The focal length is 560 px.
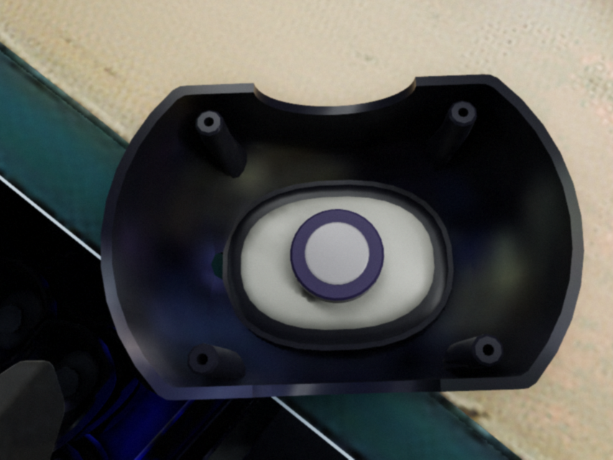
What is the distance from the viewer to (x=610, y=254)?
13.8cm

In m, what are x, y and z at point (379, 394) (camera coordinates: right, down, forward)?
(0.018, 0.041, 0.139)

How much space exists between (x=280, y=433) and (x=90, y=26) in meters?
0.38

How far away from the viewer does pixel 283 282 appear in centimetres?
12.5

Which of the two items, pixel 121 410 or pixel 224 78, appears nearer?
pixel 224 78

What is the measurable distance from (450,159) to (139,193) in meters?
0.07

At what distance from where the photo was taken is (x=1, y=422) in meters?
0.07

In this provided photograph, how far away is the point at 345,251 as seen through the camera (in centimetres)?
12.1

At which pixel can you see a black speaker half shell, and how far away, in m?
(415, 218), 0.130 m

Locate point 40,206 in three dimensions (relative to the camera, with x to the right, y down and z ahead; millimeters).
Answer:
(-71, -6, 153)

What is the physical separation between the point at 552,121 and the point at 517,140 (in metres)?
0.04

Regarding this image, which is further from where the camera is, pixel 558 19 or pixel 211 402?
pixel 211 402

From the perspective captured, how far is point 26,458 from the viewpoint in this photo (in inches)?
2.99

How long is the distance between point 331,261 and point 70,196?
0.08 metres

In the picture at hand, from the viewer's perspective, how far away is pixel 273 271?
0.413ft

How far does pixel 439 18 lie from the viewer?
15.2 cm

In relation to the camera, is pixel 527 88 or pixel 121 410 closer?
pixel 527 88

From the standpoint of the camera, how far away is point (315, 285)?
120 millimetres
